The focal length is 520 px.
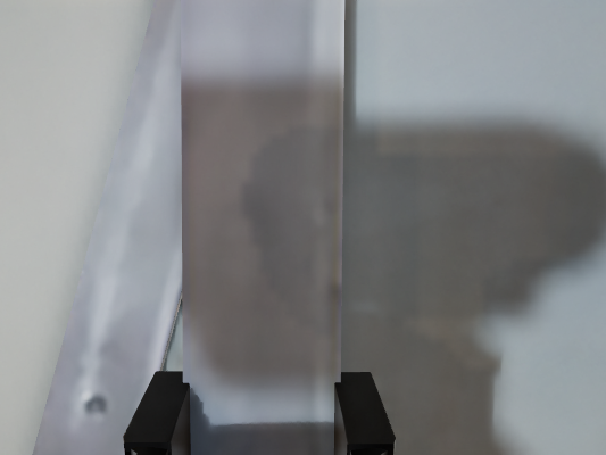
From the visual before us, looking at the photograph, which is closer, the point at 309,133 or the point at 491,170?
the point at 309,133

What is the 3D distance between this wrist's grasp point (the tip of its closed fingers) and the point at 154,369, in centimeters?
6.4

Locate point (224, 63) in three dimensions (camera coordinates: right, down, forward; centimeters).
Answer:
(-1.4, -2.8, 8.9)

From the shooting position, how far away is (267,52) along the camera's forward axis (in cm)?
8.9

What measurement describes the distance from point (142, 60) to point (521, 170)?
113 millimetres

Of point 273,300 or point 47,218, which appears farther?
point 47,218

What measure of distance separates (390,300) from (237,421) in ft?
0.243

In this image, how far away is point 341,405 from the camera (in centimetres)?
8.9

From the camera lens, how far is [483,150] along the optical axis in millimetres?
154

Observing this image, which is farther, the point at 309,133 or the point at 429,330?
the point at 429,330

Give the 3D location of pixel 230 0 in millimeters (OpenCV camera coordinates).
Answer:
(-12, -39, 88)

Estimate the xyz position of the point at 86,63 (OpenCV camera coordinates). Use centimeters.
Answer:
(-6.2, -4.7, 14.6)

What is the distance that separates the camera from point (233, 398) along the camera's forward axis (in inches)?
3.76

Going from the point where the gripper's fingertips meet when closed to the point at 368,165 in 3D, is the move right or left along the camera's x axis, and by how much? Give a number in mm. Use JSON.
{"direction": "right", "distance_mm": 27}

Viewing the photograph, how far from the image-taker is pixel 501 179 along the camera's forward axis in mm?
155

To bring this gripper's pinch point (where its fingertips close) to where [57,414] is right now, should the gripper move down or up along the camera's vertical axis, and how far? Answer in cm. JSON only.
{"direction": "down", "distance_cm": 1.9}

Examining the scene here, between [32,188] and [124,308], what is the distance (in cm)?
4.5

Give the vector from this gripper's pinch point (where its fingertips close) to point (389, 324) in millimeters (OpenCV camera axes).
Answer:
(34, -7, 60)

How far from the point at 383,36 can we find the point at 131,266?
3.86 inches

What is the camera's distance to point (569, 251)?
15.9cm

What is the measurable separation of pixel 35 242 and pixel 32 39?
2.31 inches

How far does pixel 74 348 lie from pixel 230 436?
76 mm

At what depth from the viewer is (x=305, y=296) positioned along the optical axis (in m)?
0.094

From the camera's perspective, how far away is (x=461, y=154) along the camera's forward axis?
0.154 m

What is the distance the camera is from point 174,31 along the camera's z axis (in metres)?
0.141
